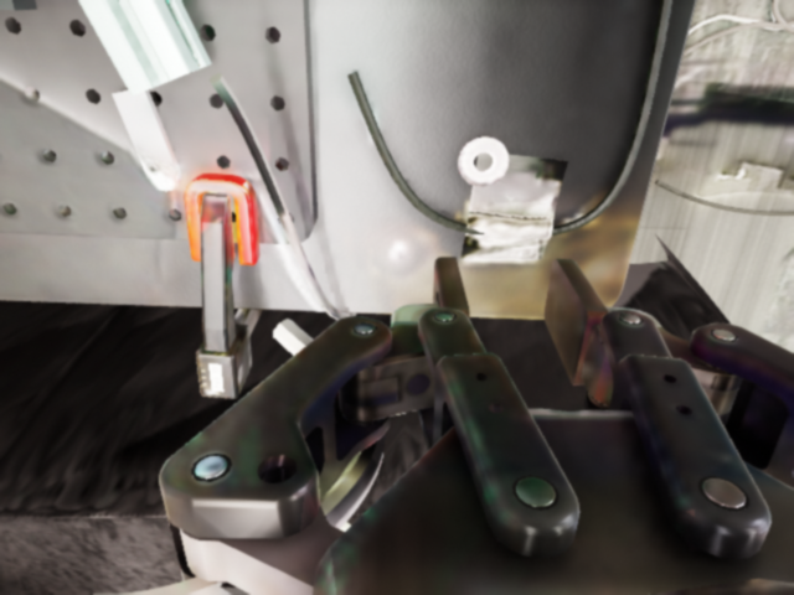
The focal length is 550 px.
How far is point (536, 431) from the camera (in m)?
0.086
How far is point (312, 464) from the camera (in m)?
0.085
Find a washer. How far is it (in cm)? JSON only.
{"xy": [467, 170], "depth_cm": 24.9}
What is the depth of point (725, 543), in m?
0.071
